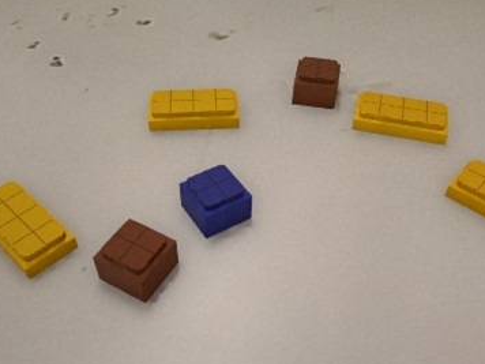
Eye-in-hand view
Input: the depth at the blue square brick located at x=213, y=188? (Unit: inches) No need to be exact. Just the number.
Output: 12
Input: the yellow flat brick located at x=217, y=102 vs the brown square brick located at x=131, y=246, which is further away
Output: yellow flat brick
